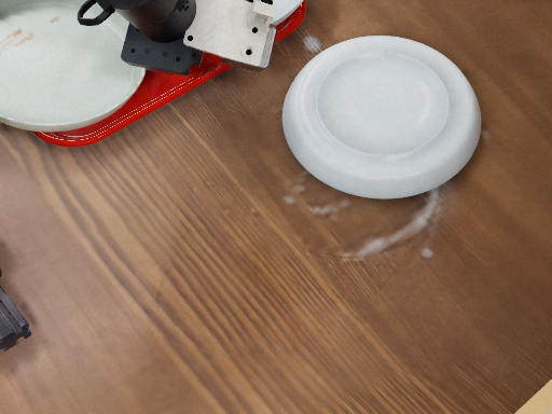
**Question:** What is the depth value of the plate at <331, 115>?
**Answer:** approximately 1.32 meters

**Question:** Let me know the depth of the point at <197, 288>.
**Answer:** approximately 1.24 meters

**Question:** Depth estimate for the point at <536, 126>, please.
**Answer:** approximately 1.34 meters

